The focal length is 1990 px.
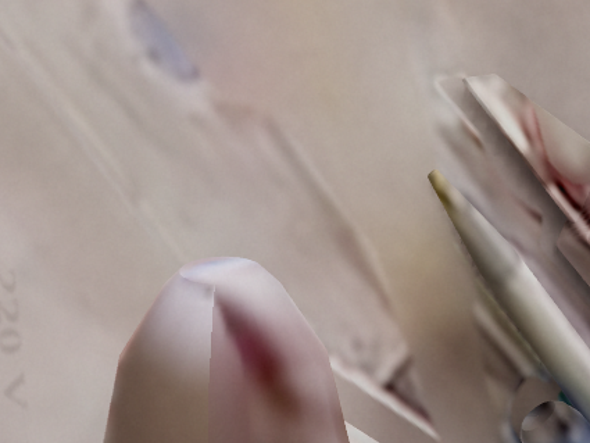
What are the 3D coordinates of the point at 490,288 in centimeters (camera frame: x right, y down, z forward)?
(3.2, 1.1, 32.5)

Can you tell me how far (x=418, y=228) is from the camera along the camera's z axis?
32.0 cm

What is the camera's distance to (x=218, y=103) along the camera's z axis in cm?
30.5

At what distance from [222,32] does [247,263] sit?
0.201 metres

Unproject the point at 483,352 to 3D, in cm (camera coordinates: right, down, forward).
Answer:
(3.0, 2.1, 32.3)

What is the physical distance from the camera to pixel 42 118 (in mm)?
290

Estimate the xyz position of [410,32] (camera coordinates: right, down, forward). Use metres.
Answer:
(0.019, -0.031, 0.324)

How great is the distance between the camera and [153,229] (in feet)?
0.974

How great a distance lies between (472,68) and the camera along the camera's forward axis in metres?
0.329

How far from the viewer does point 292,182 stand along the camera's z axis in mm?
310

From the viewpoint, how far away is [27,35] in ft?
0.953

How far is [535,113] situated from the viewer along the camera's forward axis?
330 millimetres

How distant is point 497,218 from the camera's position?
0.328 meters
